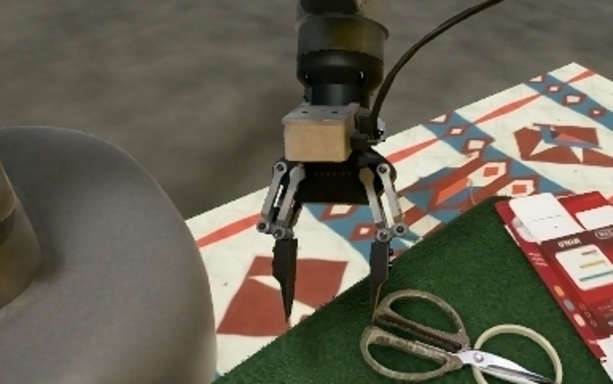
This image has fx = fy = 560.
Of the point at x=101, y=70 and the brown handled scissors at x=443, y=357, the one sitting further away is the point at x=101, y=70.
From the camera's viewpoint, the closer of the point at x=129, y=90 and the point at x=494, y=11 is the point at x=129, y=90.
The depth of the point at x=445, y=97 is 1.5 m.
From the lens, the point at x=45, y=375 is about 0.6 m away.
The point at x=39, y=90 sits 1.5 m from the camera.
